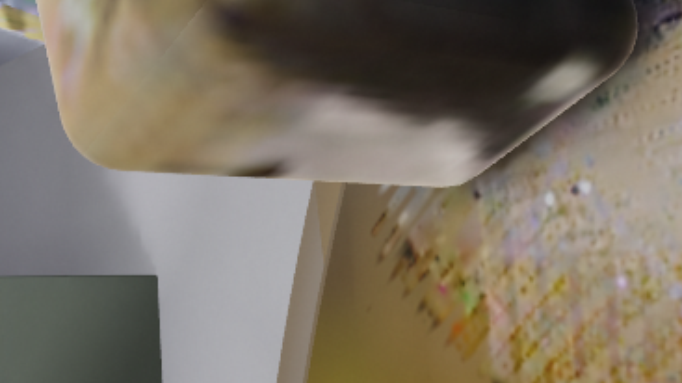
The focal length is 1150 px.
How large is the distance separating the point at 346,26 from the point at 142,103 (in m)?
0.044

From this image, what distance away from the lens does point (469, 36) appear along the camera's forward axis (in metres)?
0.239

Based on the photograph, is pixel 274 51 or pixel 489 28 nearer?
pixel 274 51

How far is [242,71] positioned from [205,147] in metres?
0.030

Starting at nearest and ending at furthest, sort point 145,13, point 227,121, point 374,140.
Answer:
1. point 145,13
2. point 227,121
3. point 374,140

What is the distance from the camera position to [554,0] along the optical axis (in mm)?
251

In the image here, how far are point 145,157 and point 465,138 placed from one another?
3.20 inches

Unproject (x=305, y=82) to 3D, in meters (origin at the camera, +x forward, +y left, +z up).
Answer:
(0.234, 0.007, 0.022)

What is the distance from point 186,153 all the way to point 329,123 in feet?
0.106

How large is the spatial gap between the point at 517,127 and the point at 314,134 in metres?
0.056

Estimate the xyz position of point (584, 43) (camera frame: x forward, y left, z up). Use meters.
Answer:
(0.260, -0.054, 0.033)

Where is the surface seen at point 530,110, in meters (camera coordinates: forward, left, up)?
(0.277, -0.045, 0.019)

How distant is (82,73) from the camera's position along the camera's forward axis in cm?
23.5

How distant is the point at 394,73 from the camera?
0.793 feet

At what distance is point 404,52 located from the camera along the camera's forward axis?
0.771 feet

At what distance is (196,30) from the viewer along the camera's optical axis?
21.1 cm

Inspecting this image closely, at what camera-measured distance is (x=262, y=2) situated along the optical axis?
0.679 ft

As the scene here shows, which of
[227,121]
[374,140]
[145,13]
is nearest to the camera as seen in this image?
[145,13]

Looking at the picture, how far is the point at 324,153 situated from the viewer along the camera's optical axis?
0.267m

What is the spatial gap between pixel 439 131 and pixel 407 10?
52 mm

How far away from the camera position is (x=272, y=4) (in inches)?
8.20

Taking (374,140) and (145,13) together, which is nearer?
(145,13)

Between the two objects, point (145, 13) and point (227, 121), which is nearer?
point (145, 13)
